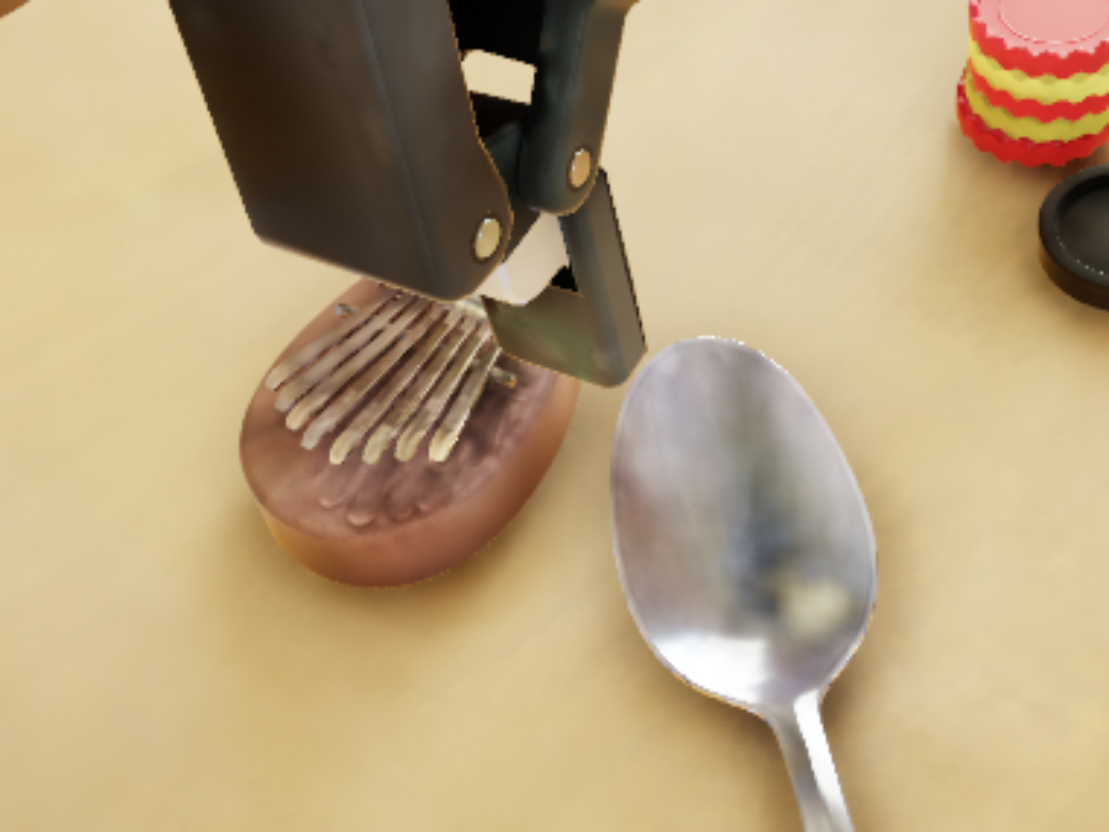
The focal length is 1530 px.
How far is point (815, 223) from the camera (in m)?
0.301
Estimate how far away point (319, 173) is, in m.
0.154
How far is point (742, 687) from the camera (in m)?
0.234
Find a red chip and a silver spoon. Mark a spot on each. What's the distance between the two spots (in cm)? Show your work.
Red chip: at (1034, 156), depth ≈ 29.8 cm
Silver spoon: at (701, 561), depth ≈ 25.0 cm
Offset in the image plane ≈ 9.7 cm
Depth offset = 29.8 - 25.0 = 4.8 cm
Total distance = √(offset in the image plane² + depth offset²) = √(9.7² + 4.8²) = 10.8 cm
